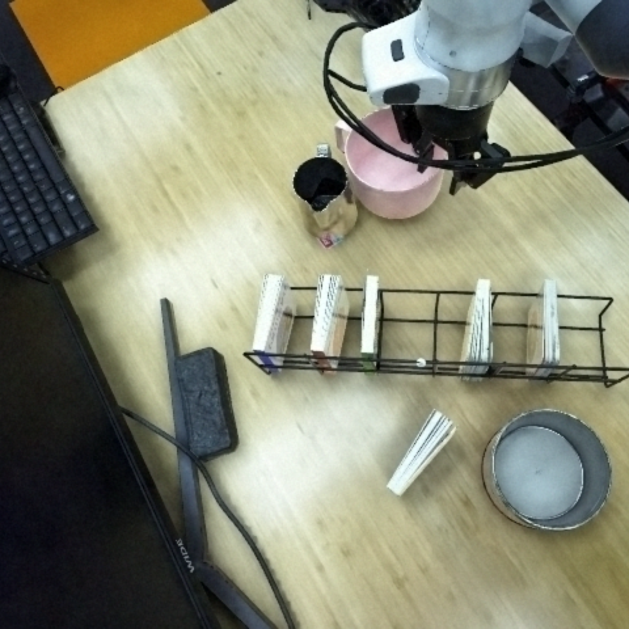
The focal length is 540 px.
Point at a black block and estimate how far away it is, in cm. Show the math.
Position in the image: (218, 422)
Edge pixels: (197, 350), (216, 458)
Apparent span = √((216 − 197)² + (458 − 350)²) = 110 px
Physical span ≈ 12.9 cm
Distance = focal length × physical span / apparent span = 540 × 12.9 / 110 = 63.3 cm
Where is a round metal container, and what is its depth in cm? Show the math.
Position in the image: (561, 480)
Edge pixels: (480, 470), (611, 470)
Apparent span = 611 − 480 = 131 px
Physical span ≈ 12.9 cm
Distance = focal length × physical span / apparent span = 540 × 12.9 / 131 = 53.2 cm
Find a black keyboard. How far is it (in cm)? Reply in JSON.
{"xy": [0, 151], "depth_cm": 71.0}
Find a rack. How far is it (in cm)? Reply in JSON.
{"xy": [315, 367], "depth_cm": 60.0}
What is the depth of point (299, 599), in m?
0.57
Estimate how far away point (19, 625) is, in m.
0.34
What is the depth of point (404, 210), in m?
0.68
